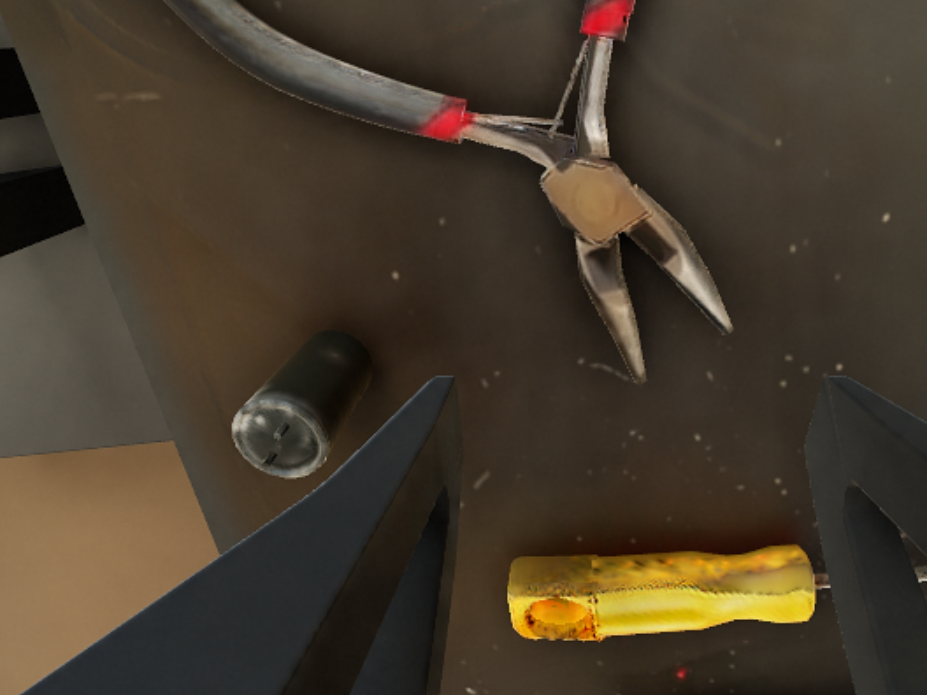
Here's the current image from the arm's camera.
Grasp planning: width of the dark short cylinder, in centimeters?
1.6

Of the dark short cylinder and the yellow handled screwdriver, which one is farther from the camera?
yellow handled screwdriver

